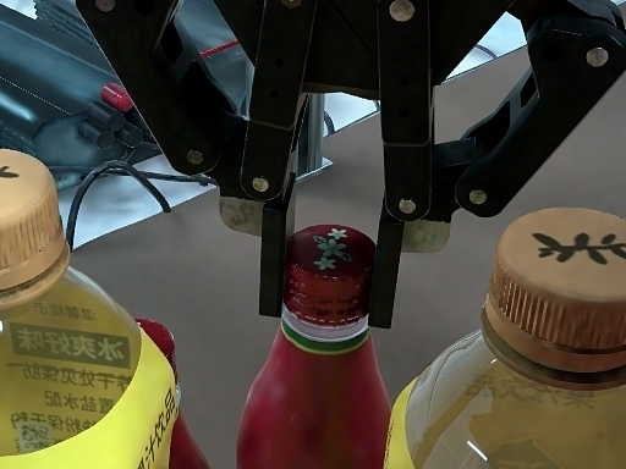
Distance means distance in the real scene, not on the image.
| the spot at pixel (428,175) → the spot at pixel (115,462) length | 11.1 centimeters. |
| the spot at pixel (401,248) distance from lens | 28.7 centimeters. |
| camera depth of the spot at pixel (329,346) | 30.1 centimeters. |
| distant one of the spot at pixel (428,175), the spot at pixel (92,109) | The spot at pixel (92,109). |
| the spot at pixel (115,462) distance from viewpoint | 20.5 centimeters. |
| farther from camera (the spot at pixel (459,119) vs the spot at pixel (203,323)) | The spot at pixel (459,119). |
| est. distance the spot at pixel (329,346) to the spot at pixel (401,248) | 3.7 centimeters. |
| Distance (the spot at pixel (203,323), the spot at pixel (92,109)) | 20.0 centimeters. |
